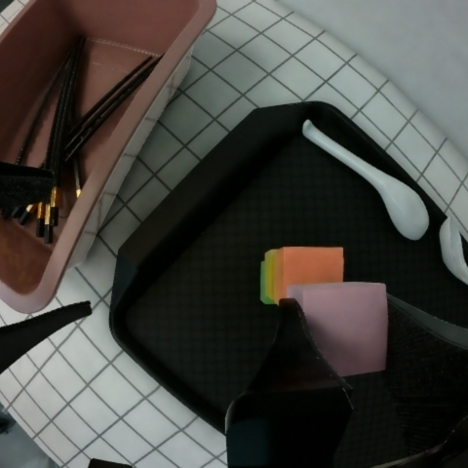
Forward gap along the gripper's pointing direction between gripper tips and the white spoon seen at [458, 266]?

0.126 meters

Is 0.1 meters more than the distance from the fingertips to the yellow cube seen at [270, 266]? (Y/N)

Y

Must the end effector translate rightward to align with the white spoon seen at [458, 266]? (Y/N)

Y

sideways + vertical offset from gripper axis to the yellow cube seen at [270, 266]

left by 0.016 meters, then down by 0.012 meters

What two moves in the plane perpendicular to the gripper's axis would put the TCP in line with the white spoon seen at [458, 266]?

right by 0.198 meters, then down by 0.043 meters

